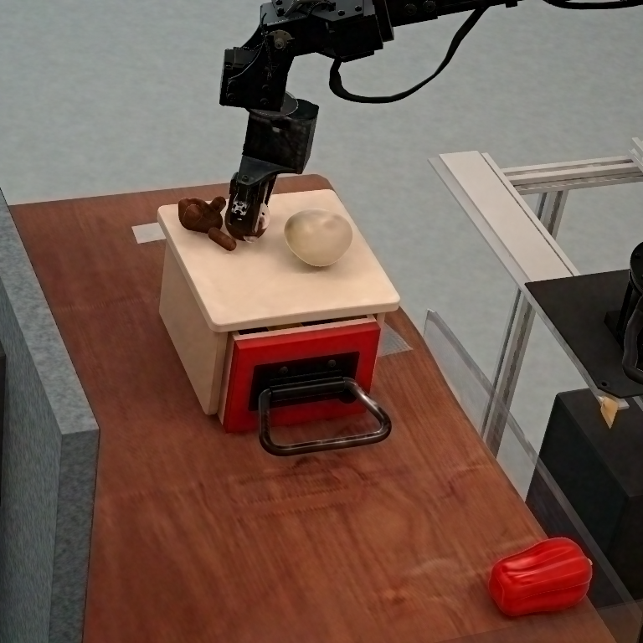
**Question:** How far does the camera sit from the red drawer at 328,363?
1. 9.1 ft
2. 4.5 ft
**Answer:** 2

**Question:** Estimate the distance that separates the red ridged toy at 537,580 and the brown plush monkey at 193,210.
1. 2.6 ft
2. 1.3 ft
**Answer:** 2

**Question:** depth from camera for the red ridged toy at 537,580
1. 6.2 ft
2. 4.1 ft
3. 9.2 ft
**Answer:** 2

**Question:** Depth to pixel 469,0, please.
1. 4.2 ft
2. 7.9 ft
**Answer:** 1

